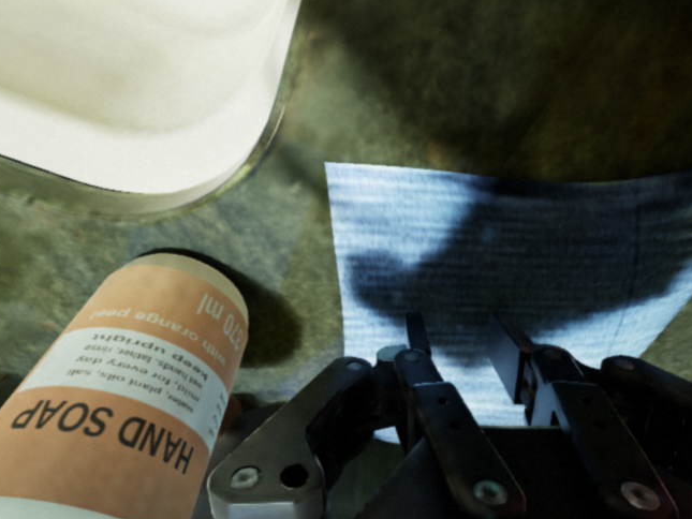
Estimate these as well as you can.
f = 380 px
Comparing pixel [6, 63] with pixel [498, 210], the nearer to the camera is pixel [498, 210].
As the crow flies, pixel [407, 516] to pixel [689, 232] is 16.1 cm.
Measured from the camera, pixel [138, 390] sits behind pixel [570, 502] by 5.1 cm.
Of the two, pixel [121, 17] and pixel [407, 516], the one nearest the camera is pixel [407, 516].
